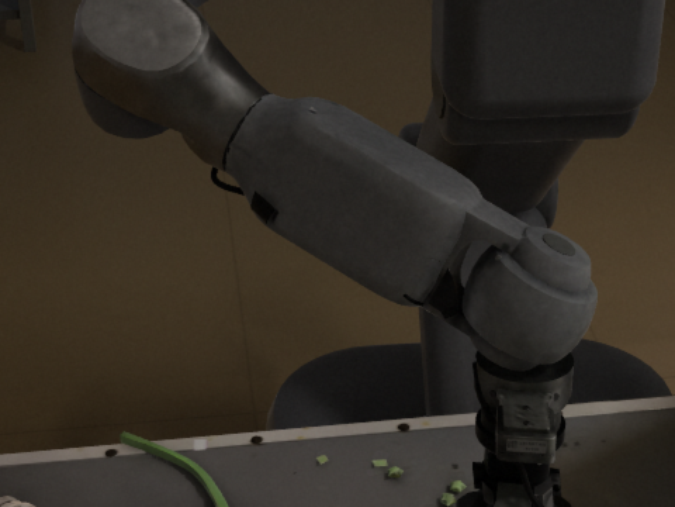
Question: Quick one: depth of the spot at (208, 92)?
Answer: 1.10 m.

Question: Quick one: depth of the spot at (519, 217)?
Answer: 1.87 m.

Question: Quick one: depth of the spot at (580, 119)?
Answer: 1.47 m.

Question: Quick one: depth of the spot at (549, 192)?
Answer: 1.87 m.

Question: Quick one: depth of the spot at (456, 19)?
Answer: 1.38 m.

